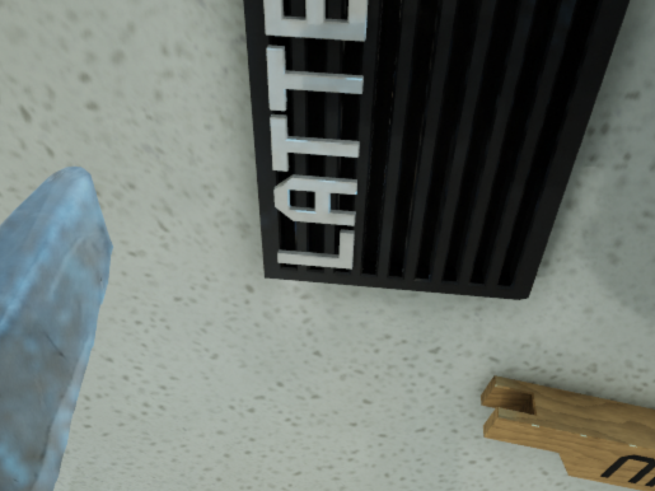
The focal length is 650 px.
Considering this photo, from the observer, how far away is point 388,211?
176 millimetres

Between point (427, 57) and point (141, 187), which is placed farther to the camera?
point (141, 187)

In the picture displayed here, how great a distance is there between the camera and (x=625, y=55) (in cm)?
15.0

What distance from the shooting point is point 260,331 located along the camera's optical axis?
0.235 metres

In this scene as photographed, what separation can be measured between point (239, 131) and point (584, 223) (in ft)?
0.329

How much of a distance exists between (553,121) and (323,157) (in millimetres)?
59

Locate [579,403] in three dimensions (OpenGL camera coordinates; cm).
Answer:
(9.1, -5.7, -23.5)

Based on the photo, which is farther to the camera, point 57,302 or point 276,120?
point 276,120

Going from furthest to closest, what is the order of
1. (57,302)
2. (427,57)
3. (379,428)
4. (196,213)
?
(379,428), (196,213), (427,57), (57,302)

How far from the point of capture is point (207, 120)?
174mm

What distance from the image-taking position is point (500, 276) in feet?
0.637

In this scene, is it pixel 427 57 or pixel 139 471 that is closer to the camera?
pixel 427 57

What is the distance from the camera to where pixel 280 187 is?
0.172 meters

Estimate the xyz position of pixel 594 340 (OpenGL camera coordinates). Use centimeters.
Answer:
(9.0, -3.2, -21.9)

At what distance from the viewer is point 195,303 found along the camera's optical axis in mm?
228

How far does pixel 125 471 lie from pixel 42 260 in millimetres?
267

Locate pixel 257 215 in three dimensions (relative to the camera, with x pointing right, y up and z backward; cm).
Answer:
(-2.1, 0.9, -19.6)

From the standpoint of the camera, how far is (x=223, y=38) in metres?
0.157

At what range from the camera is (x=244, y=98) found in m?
0.168

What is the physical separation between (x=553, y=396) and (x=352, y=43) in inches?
6.02

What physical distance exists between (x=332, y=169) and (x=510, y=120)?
0.046m

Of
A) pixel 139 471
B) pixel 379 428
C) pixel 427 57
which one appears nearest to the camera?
pixel 427 57

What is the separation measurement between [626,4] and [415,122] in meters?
0.053
